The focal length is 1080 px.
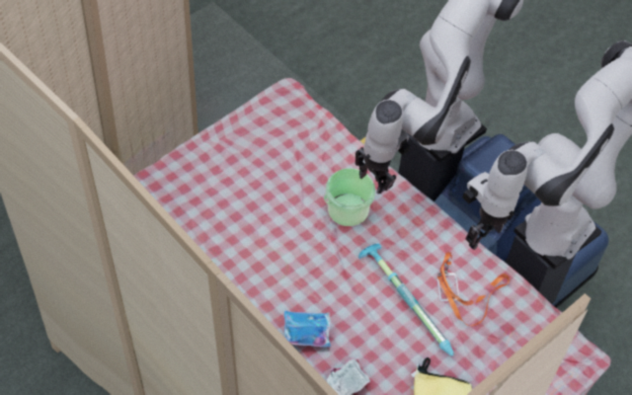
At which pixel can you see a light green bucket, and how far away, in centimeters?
(349, 207), 315.7 centimeters

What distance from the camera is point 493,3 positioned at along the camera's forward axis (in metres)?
2.87

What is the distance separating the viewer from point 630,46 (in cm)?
278.6

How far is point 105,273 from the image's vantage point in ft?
9.10

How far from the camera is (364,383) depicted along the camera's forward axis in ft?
9.58

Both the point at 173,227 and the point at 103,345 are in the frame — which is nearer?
the point at 173,227

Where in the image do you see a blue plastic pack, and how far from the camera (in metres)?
(302, 335), 2.963 metres

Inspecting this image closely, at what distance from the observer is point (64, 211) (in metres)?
2.70

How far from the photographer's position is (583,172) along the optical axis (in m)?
2.65

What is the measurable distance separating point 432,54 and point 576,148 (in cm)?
51.8

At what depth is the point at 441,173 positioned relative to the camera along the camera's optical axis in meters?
3.52

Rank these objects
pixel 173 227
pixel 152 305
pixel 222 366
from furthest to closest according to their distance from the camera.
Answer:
pixel 152 305 → pixel 222 366 → pixel 173 227

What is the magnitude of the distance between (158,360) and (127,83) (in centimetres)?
101.2

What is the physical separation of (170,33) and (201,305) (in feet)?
5.29

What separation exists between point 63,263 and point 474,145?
161.1cm

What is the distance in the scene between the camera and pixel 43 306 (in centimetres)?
349.1

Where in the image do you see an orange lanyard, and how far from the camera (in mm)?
[445, 284], 3140 mm

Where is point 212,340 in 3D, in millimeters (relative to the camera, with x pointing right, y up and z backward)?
(-223, -308, -2330)

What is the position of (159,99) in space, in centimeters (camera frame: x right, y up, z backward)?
(-54.6, 34.3, -376.6)

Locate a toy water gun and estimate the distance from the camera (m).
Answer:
(443,345), 3.002 m

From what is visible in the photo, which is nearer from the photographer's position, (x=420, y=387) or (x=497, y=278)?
(x=420, y=387)
